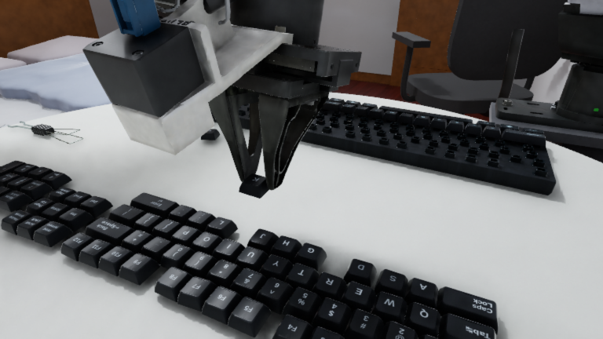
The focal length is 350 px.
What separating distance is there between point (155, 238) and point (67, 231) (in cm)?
7.3

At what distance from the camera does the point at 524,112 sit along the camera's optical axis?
1.478 ft

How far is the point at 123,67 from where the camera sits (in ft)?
0.405

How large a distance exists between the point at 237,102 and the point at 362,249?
0.438 ft

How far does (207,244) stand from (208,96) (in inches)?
4.73

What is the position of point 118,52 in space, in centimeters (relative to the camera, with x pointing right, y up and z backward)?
(-6.5, 4.2, -12.3)

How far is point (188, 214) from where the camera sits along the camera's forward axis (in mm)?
266

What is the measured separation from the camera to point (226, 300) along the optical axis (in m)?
0.194

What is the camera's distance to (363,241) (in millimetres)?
255

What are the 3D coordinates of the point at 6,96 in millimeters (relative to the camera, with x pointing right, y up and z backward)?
(-1308, 326, -1536)

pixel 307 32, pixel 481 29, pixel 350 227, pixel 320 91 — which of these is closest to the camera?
pixel 307 32

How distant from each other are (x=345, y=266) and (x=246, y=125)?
0.258 m

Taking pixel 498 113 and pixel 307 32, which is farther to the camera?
pixel 498 113

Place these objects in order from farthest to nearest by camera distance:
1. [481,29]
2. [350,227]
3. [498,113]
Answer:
[481,29], [498,113], [350,227]

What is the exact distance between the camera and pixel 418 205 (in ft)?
0.965

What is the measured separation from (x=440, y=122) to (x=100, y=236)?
0.359 meters

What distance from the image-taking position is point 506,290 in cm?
21.4

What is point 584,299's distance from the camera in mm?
208

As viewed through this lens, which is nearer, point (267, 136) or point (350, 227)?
point (267, 136)

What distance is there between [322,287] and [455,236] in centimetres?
11.9

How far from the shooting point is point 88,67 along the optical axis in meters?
1.602

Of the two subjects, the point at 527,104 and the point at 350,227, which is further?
the point at 527,104

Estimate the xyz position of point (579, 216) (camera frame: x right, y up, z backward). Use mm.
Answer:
(225, -38, -281)
